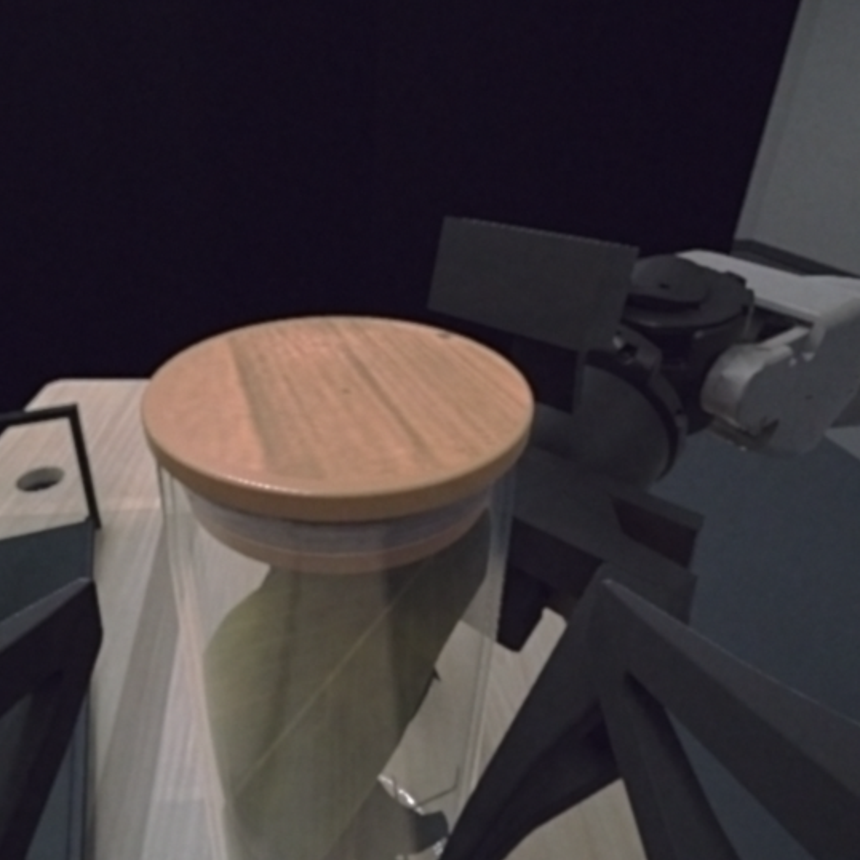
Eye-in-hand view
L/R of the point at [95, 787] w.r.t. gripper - left
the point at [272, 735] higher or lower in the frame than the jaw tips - lower
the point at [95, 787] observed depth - 0.38 m
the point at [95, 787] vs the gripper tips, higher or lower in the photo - lower
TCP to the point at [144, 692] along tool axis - 0.24 m
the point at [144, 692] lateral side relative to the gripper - left
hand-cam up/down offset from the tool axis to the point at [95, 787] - 0.31 m down
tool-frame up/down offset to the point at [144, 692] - 0.30 m down
